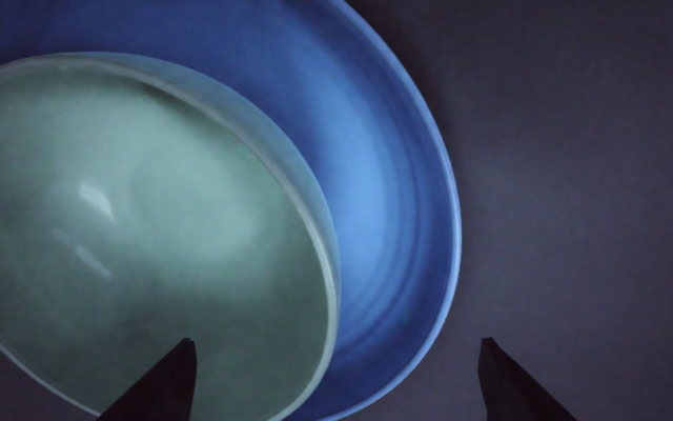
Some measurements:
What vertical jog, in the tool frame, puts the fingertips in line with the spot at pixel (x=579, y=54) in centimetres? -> 6.2 centimeters up
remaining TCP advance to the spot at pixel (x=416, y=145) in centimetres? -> 6.1 centimeters
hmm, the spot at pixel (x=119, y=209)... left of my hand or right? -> Left
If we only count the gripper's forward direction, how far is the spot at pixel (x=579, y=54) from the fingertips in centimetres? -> 6.2 centimeters
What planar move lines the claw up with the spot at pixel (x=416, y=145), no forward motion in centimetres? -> 2.5 centimeters to the right; 3.3 centimeters up
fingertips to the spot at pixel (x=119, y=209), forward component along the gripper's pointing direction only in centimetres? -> 8.7 centimeters
